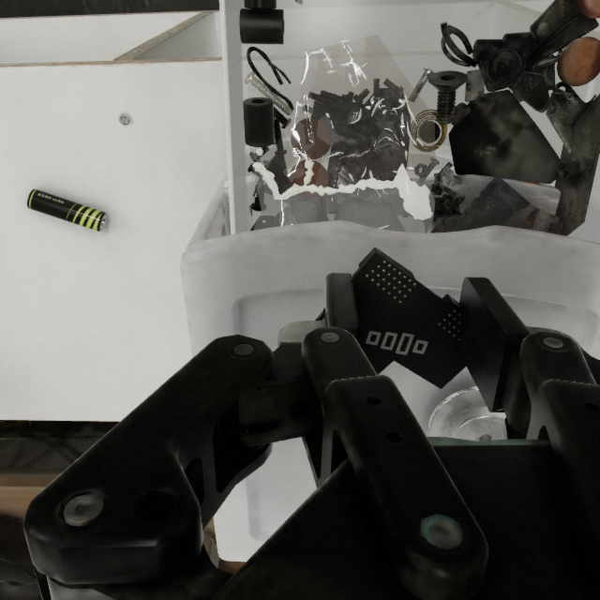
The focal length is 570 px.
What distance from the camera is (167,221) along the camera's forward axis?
40.0 centimetres

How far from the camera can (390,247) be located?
8.13 inches

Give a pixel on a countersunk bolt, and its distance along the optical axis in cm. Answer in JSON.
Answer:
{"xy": [454, 81], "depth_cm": 22.4}

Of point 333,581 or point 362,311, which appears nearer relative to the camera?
point 333,581

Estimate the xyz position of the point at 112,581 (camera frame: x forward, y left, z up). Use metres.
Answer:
(0.077, 0.025, -0.038)

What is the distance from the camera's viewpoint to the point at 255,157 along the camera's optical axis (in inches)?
9.76

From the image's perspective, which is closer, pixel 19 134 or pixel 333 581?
pixel 333 581

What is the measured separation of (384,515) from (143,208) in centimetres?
35.4

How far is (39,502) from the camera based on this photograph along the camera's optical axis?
0.079m

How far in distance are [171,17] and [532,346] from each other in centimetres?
60.2

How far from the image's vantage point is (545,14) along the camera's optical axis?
0.224 m

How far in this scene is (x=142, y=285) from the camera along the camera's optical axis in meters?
0.429

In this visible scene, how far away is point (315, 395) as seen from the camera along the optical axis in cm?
12.1

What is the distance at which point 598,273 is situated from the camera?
0.206 meters

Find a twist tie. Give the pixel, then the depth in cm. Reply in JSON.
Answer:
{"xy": [248, 54], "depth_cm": 23.0}

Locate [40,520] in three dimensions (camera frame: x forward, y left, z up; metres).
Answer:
(0.077, 0.035, -0.030)

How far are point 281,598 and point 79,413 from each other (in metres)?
0.479

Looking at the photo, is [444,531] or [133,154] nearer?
[444,531]

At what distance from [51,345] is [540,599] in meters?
0.457
